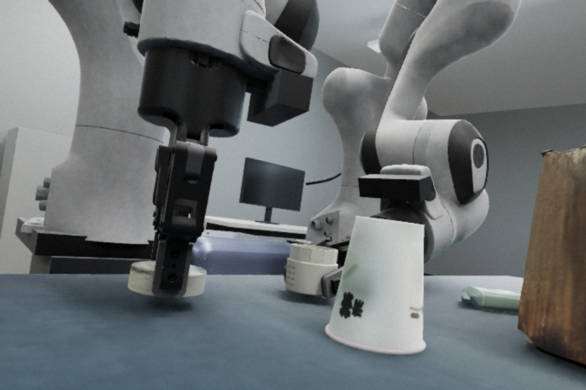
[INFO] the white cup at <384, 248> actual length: 3.5 in
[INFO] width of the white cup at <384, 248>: 2.3 in
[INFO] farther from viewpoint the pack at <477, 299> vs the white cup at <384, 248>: the pack
